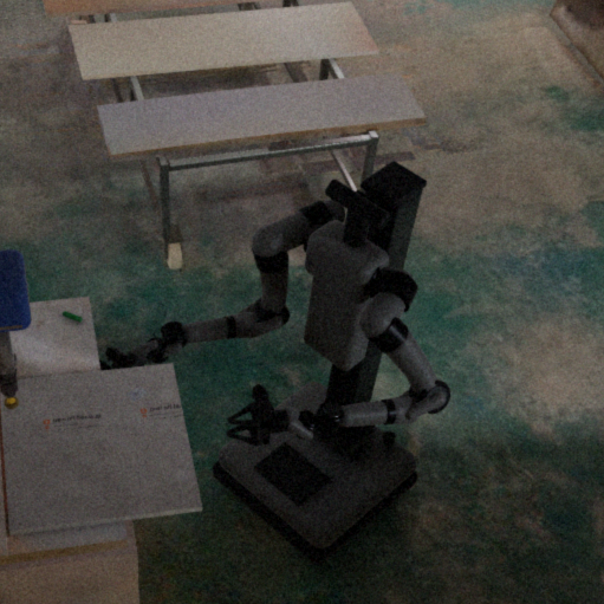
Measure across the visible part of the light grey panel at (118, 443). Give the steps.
Real span ≈ 43.9 cm
Opposite edges: (4, 458), (187, 435)
Apparent span = √((187 - 4)² + (458 - 435)²) = 184 px
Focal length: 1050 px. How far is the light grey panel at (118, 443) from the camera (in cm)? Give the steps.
Depth = focal length × real span / apparent span = 1050 × 43.9 / 184 = 250.5 cm
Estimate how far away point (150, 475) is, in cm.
246.2
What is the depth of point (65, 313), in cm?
278.4
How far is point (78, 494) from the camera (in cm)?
242.4
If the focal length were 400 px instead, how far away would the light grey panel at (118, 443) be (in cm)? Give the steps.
Depth = focal length × real span / apparent span = 400 × 43.9 / 184 = 95.4 cm
